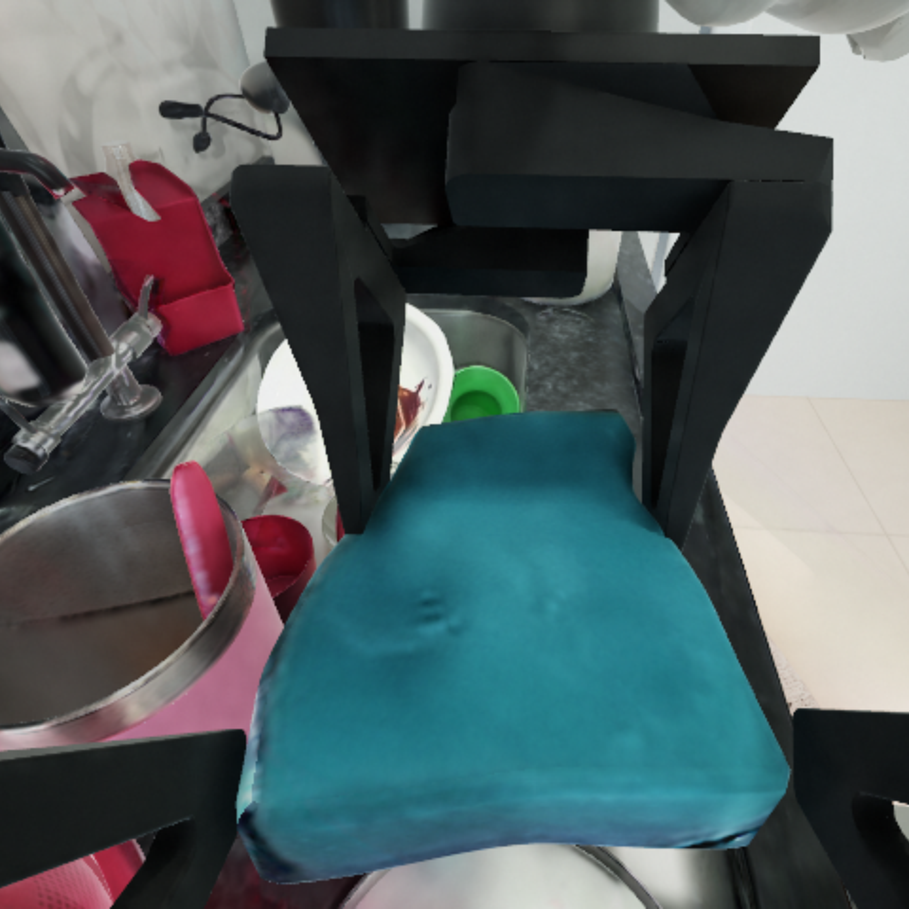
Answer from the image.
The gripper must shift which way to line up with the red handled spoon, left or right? left
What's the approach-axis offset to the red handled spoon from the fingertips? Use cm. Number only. 10.8
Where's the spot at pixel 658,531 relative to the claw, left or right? right
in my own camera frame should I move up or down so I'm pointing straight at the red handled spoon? up
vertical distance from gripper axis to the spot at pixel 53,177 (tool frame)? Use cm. up by 21.3
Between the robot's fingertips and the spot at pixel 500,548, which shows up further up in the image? the spot at pixel 500,548
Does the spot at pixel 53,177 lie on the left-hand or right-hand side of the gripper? left
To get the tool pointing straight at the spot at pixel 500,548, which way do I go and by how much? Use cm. left by 0.3, up by 3.1
